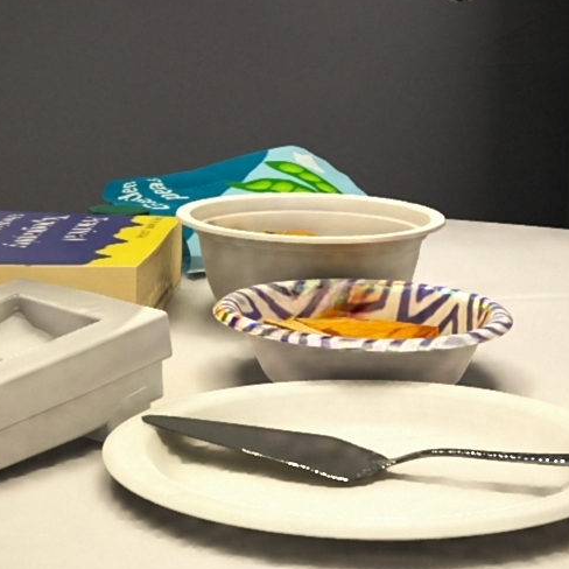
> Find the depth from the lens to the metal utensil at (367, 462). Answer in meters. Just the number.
0.821
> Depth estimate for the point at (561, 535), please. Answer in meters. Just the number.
0.751
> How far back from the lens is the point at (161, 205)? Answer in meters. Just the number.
1.280
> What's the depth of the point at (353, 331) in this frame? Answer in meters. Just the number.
0.987
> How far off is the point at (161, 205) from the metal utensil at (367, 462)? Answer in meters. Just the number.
0.491
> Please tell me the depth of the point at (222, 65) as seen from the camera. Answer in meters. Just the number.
3.208
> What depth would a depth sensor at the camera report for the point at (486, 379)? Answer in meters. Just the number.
0.987
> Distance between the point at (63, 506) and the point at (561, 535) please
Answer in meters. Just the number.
0.199
